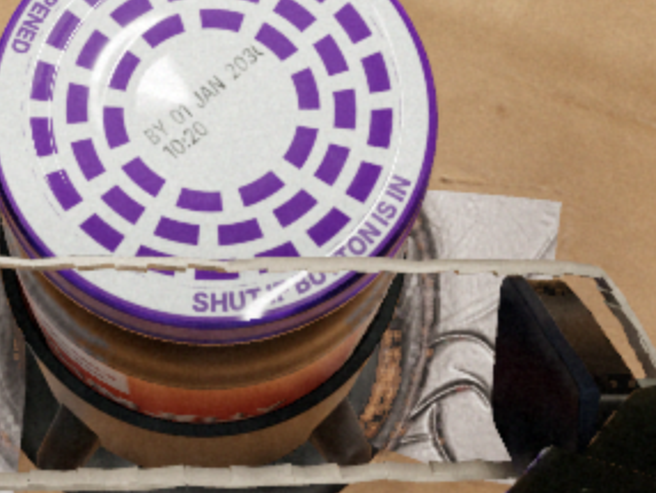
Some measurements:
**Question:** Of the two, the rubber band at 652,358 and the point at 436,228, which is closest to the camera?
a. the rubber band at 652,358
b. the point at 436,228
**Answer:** a

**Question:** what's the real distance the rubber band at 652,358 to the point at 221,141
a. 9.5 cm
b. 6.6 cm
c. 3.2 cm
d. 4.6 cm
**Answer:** b

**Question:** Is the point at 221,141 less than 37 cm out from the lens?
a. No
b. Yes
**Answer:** b

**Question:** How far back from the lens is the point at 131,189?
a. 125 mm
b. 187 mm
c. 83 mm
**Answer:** b

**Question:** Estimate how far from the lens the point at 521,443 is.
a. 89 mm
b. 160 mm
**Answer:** b

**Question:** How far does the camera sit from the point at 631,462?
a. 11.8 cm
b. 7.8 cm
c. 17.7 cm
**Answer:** a

